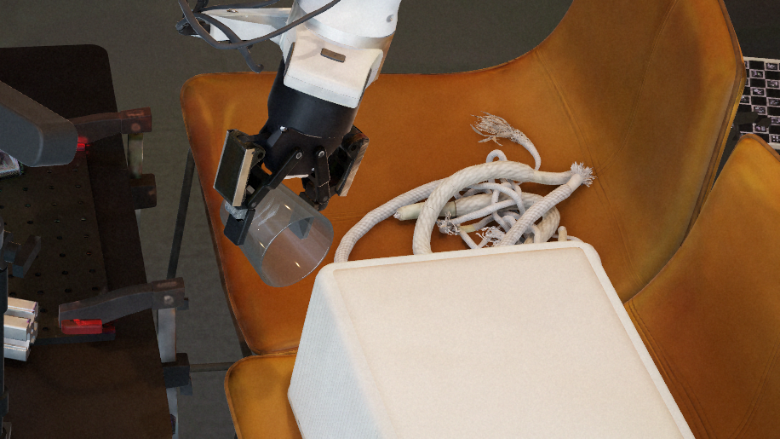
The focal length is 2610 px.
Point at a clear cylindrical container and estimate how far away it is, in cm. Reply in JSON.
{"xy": [299, 244], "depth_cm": 227.2}
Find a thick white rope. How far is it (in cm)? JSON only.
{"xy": [438, 205], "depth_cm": 270.3}
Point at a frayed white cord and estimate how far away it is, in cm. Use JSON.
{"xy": [511, 135], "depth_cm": 283.4}
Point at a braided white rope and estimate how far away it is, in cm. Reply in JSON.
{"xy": [342, 251], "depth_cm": 265.6}
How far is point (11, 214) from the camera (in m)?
2.50
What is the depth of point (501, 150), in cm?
283.1
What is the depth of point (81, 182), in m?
2.55
